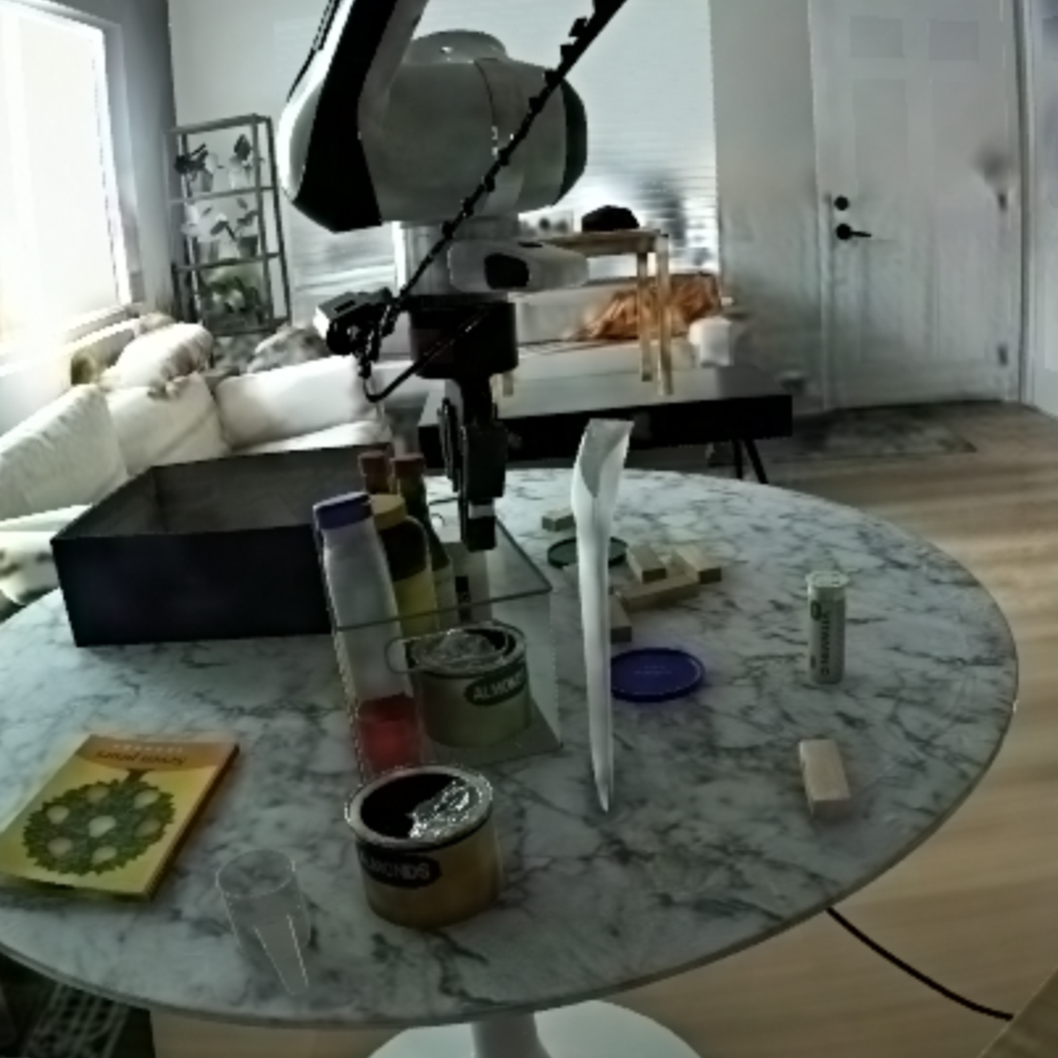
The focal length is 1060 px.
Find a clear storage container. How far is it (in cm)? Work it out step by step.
Position in the image: (503, 717)
Edge pixels: (339, 672), (552, 629)
Size in the image = √((552 - 339)² + (672 - 629)²) = 217 px
True size ≈ 14.7 cm
Depth = focal length · true size / size in the image = 1060 · 14.7 / 217 = 71.8 cm
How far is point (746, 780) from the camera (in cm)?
70.4
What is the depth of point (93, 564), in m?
0.942
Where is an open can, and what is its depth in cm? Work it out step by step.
Position in the image: (411, 890)
Edge pixels: (358, 862), (494, 828)
Size in the image = √((494 - 358)² + (862 - 828)²) = 140 px
True size ≈ 8.1 cm
Depth = focal length · true size / size in the image = 1060 · 8.1 / 140 = 61.3 cm
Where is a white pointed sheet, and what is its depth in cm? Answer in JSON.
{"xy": [585, 490], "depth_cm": 57.2}
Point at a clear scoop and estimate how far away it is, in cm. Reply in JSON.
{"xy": [275, 893], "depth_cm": 53.3}
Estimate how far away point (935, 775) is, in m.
0.690
